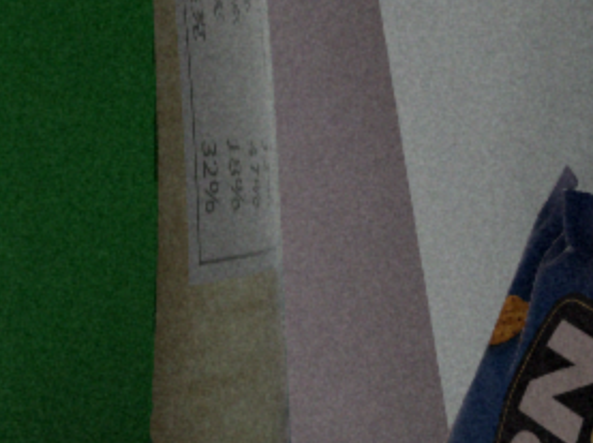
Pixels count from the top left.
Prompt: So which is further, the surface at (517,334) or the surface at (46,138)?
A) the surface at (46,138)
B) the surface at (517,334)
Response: B

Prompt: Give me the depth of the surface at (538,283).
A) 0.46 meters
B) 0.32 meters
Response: A

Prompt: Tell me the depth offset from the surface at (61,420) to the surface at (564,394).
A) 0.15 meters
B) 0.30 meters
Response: B

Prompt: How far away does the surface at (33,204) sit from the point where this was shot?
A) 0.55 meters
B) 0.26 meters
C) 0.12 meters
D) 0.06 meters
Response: C

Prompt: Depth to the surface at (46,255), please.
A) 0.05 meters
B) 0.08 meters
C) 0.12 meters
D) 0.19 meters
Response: C

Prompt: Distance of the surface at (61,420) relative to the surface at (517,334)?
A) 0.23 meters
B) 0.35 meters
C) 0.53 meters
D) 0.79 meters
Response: B

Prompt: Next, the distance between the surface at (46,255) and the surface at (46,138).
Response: 0.01 meters

